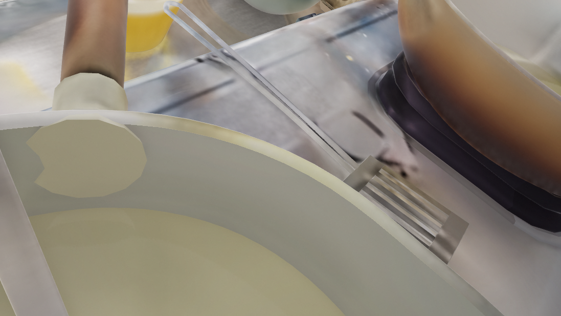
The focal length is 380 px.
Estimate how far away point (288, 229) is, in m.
0.132
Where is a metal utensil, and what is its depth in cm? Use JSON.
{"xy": [449, 231], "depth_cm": 25.5}
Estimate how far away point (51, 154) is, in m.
0.107
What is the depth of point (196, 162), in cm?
12.1
